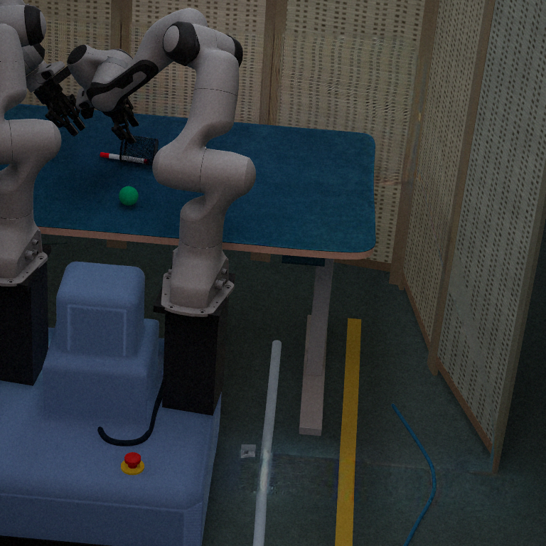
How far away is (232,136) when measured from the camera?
467.6 centimetres

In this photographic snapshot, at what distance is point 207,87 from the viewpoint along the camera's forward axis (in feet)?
12.26

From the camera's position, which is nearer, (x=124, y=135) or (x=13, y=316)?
(x=13, y=316)

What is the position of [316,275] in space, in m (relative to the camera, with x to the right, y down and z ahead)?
(0.131, 0.007, 4.574)

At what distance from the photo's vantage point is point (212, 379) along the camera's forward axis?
158.37 inches

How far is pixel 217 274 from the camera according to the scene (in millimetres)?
3858

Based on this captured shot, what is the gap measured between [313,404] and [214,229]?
1020 millimetres

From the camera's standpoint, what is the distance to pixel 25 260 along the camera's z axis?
393.2 cm

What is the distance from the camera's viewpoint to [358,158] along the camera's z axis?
181.49 inches

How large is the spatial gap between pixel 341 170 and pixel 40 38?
1052 millimetres

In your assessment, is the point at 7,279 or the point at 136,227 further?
the point at 136,227

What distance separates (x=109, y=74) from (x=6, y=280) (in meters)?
0.64

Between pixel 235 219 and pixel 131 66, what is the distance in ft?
1.78

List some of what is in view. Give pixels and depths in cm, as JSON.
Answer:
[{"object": "black pen cup", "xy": [144, 141], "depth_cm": 449.6}, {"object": "green ball", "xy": [131, 197], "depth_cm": 425.1}]

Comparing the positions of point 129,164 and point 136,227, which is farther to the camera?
point 129,164

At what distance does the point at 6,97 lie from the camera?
12.434ft

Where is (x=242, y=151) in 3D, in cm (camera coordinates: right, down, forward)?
(-9.3, -36.5, 459.5)

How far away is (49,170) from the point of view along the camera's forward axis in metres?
4.42
